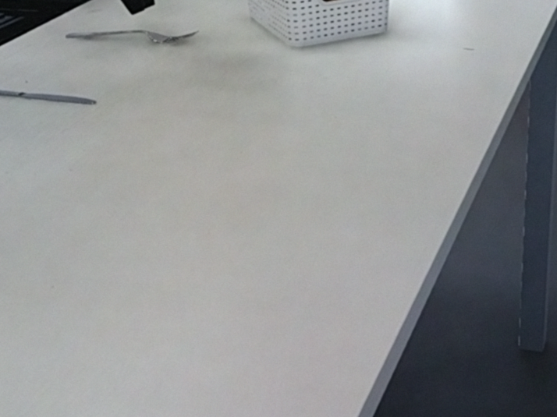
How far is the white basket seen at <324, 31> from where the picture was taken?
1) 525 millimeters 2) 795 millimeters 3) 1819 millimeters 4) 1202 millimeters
4
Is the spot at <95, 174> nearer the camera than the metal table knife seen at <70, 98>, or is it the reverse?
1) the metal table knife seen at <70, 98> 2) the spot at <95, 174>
2
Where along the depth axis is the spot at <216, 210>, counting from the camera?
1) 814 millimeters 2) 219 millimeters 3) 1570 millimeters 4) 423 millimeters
1
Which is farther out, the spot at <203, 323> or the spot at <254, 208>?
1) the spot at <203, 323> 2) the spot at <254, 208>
2
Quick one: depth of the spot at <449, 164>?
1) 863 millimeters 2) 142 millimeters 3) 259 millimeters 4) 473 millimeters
1
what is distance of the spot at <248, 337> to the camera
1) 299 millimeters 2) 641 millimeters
2
